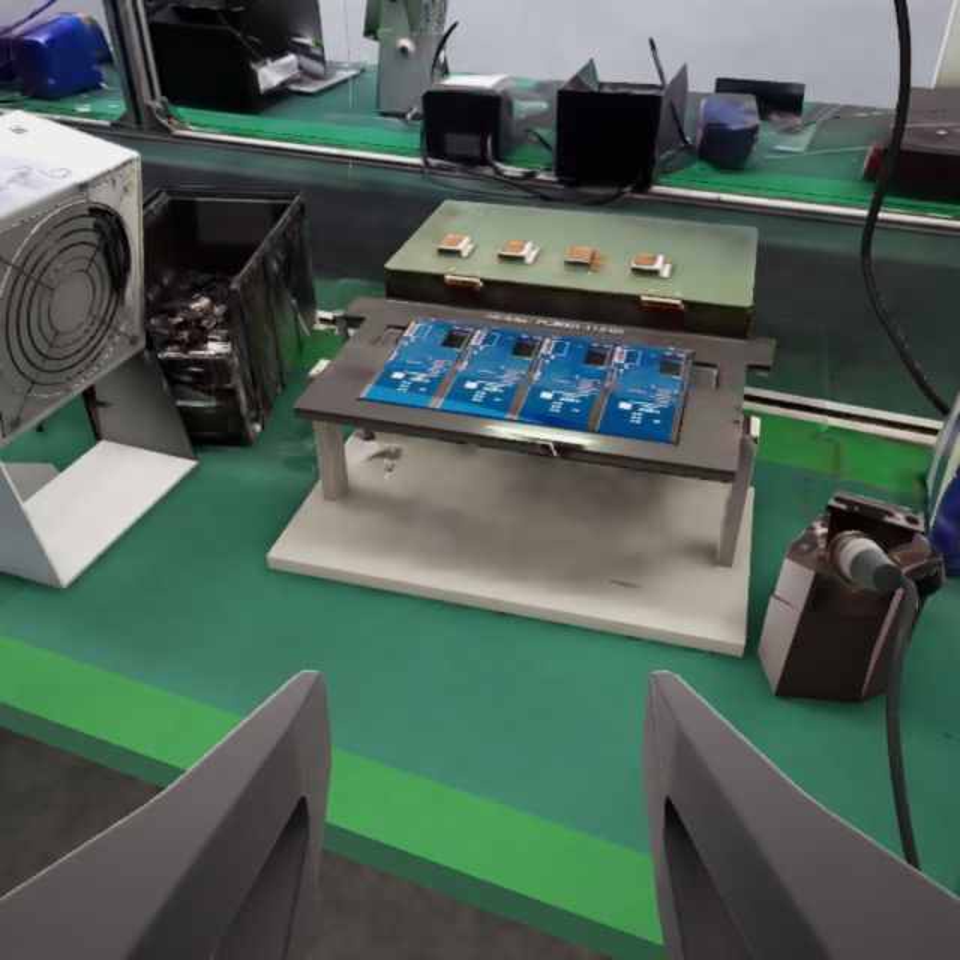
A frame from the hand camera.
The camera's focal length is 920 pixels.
- Along the line the hand is pointing, how far ahead of the fingertips does the blue circuit board panel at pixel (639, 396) lie? Use a full sentence.
- The forward offset of the blue circuit board panel from the gripper's fingertips along the gripper's axis is 0.404 m.
- How far away along the pointing direction is pixel (623, 441) from the gripper fingertips? Use a full sentence.
- The remaining forward travel before the fingers are even with pixel (623, 441) is 0.360 m.
- If the hand keeps moving straight where it points, how far until the fingertips are level with pixel (897, 612)? Use a full sentence.
- The axial distance from the jaws to pixel (897, 612) is 0.284 m.
- So is the blue circuit board panel left of the fingers, or right of them? Use a full sentence.
- To center on the blue circuit board panel, the arm must translate right.
- Distance the end effector must still advance to draw even with pixel (534, 393)? Use a full sentence.
- Moving straight along its axis, the tool tip reaches the level of pixel (534, 393) after 0.407 m.
